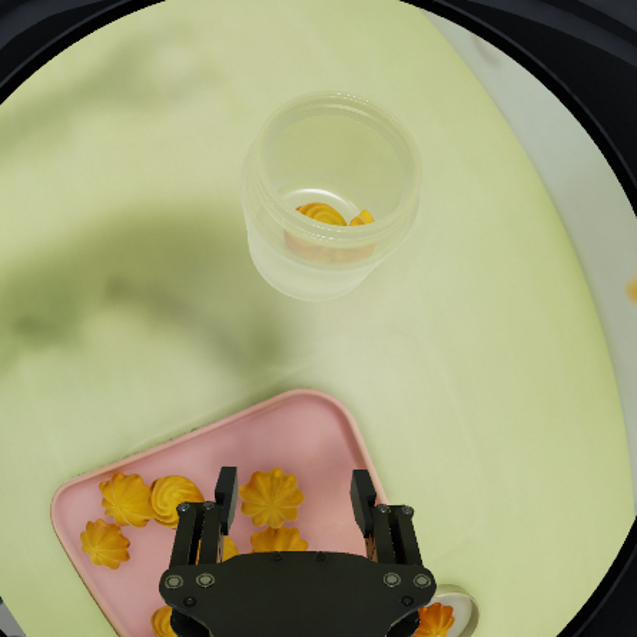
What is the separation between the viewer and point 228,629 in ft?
0.277

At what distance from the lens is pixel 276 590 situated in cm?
10.1

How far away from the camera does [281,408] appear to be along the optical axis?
0.253 metres

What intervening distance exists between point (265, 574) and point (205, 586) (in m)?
0.020

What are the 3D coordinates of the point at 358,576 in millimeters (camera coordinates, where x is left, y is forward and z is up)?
(-16, 108, -82)

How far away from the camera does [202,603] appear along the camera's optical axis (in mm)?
92

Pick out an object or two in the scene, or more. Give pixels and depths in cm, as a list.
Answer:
- clear jar [287, 162]: 22.2 cm
- star cookie [274, 496]: 22.9 cm

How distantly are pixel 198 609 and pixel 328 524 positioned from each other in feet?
0.572

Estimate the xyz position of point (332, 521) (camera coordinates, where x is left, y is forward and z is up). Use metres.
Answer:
(-0.013, 0.249, -0.140)

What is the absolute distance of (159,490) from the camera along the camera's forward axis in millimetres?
228

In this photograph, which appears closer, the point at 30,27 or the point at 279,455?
the point at 30,27

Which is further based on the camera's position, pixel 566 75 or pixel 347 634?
pixel 347 634

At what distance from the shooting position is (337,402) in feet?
0.814

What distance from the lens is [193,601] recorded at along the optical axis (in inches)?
3.61

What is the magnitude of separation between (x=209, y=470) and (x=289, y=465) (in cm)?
5.4

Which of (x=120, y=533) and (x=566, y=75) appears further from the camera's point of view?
(x=120, y=533)

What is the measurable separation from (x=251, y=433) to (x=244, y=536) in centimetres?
7.6

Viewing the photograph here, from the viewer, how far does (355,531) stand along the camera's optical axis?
250 millimetres
